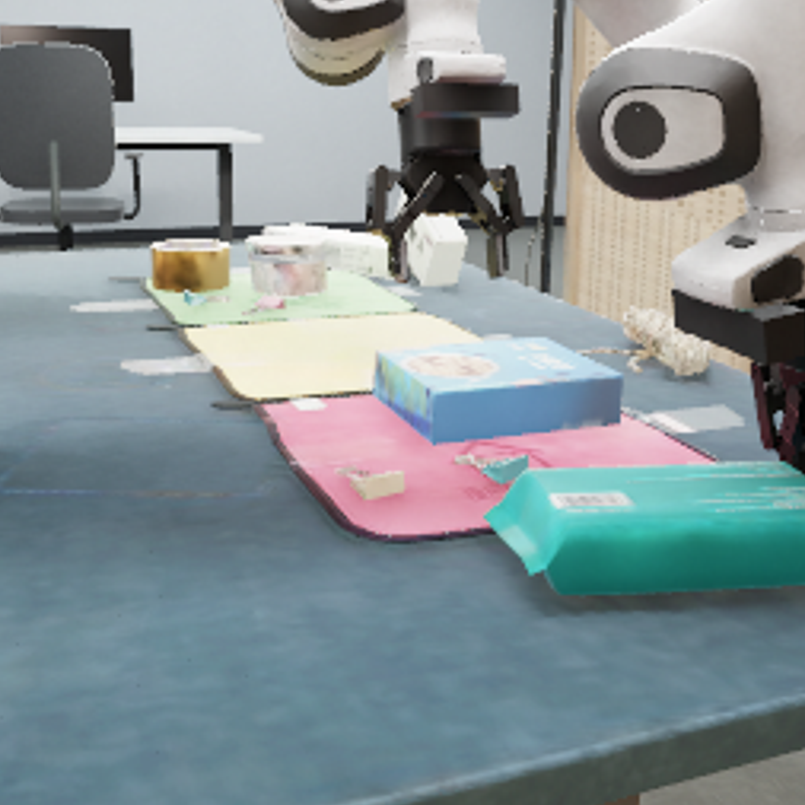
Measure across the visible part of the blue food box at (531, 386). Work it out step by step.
True span ≈ 20.3 cm
Opposite edges: (378, 399), (623, 379)
Span in pixels = √((623 - 378)² + (399 - 379)²) = 246 px
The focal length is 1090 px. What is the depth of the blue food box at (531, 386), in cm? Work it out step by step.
Distance = focal length · true span / span in pixels = 1090 · 20.3 / 246 = 89.9 cm
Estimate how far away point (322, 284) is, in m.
1.391
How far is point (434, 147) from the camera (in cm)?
96.4
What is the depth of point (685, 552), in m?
0.586
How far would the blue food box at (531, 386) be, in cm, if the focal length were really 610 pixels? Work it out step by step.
Distance = focal length · true span / span in pixels = 610 · 20.3 / 246 = 50.3 cm
